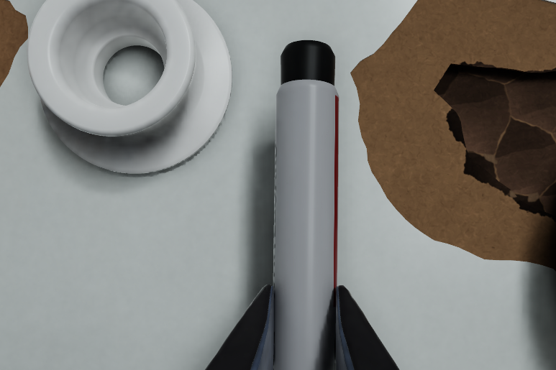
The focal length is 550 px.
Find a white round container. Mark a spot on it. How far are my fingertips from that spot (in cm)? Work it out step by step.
Where the fingertips would meet: at (304, 300), depth: about 13.4 cm
White round container: at (162, 135), depth: about 16.5 cm
Forward = object depth - fingertip depth = 16.5 - 13.4 = 3.1 cm
Right of the fingertips: about -4.3 cm
Down from the fingertips: about -4.6 cm
Distance = sqrt(forward^2 + right^2 + down^2) = sqrt(3.1^2 + (-4.3)^2 + (-4.6)^2) = 7.0 cm
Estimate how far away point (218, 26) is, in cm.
17.1
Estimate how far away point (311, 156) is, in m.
0.128
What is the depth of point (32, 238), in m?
0.169
